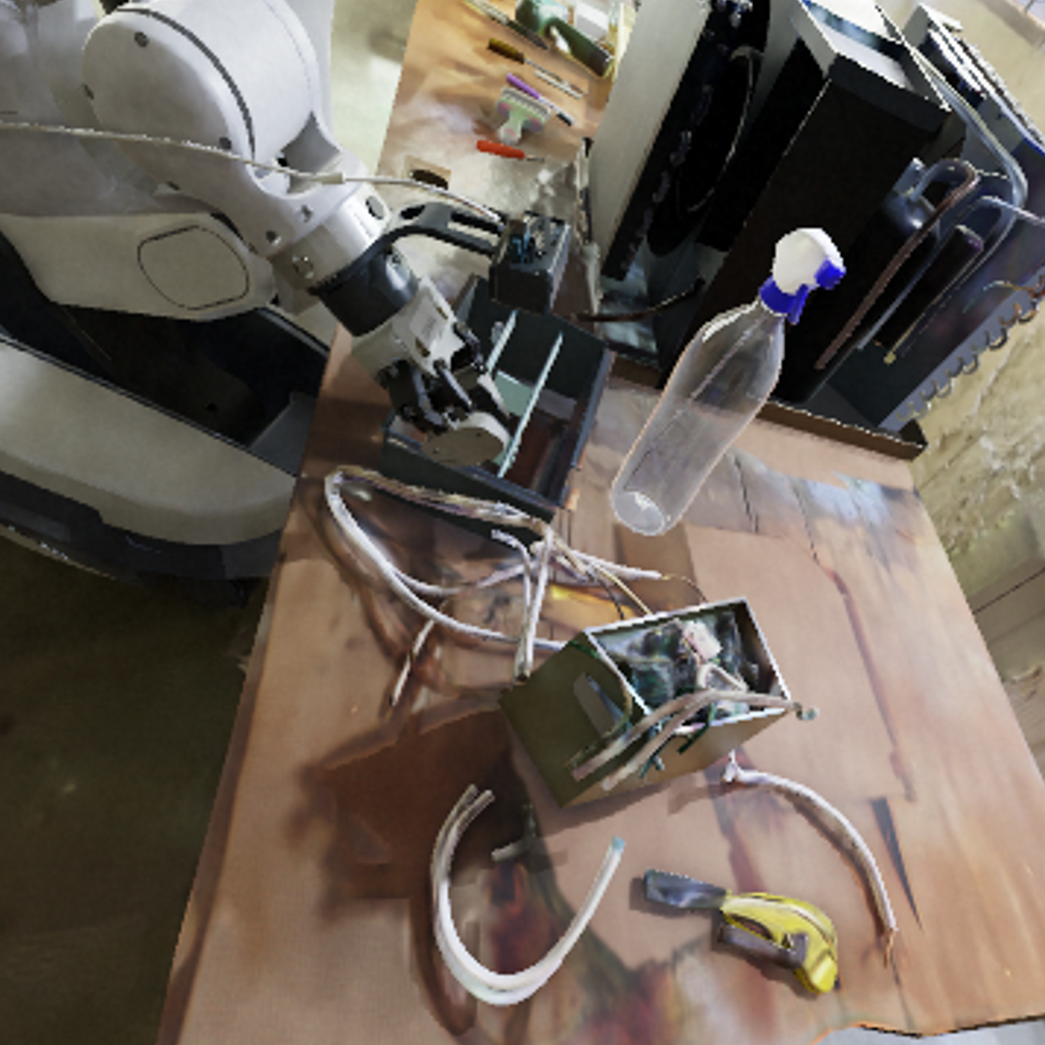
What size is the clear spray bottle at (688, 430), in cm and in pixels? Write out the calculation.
Physical size: about 23.1 cm
Opposite edges: (626, 523), (769, 309)
Apparent size = sqrt((769 - 626)^2 + (523 - 309)^2) = 257 px
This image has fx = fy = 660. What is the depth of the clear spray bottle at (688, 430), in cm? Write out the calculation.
Depth = focal length * physical size / apparent size = 660 * 23.1 / 257 = 59.3 cm
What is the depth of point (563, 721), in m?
0.459
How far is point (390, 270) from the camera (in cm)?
40.0
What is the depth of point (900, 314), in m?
0.776
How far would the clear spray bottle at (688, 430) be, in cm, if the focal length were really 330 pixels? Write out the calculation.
Depth = focal length * physical size / apparent size = 330 * 23.1 / 257 = 29.7 cm
